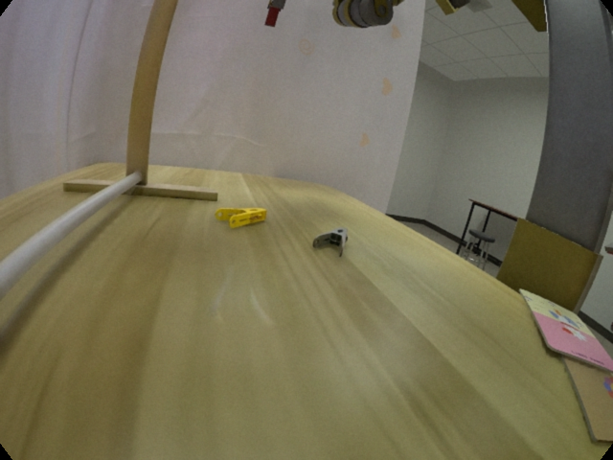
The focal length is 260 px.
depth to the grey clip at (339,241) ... 24cm
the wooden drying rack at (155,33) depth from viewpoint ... 20cm
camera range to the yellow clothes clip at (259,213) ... 26cm
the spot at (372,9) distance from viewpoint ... 39cm
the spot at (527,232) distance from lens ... 27cm
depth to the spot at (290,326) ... 12cm
